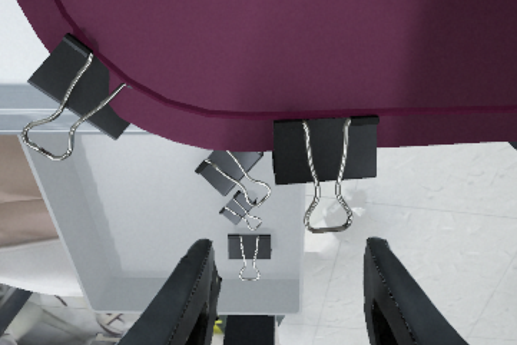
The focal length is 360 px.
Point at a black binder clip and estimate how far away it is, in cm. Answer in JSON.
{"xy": [338, 156], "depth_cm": 7.4}
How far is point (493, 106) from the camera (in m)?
0.07
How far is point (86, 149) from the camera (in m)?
0.19
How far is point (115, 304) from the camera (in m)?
0.22
